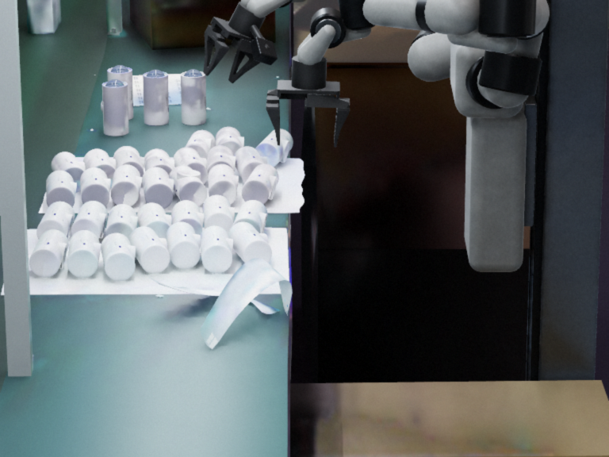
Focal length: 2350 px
### Which is the far one, the white cylinder seen at x=130, y=177 or the curled paper strip seen at x=250, y=283? Answer in a sentence.
It's the white cylinder.

### Under 660 cm from the camera, the spot at x=118, y=412? (Y/N)
Y

### Range to the spot at x=538, y=68? I need it in centimeters. Round it. Answer in a sentence.
It's 387 cm away.

### Say the depth of the spot at x=323, y=72. I need it in centimeters. Round it. Tell me briefly.
Depth: 382 cm.

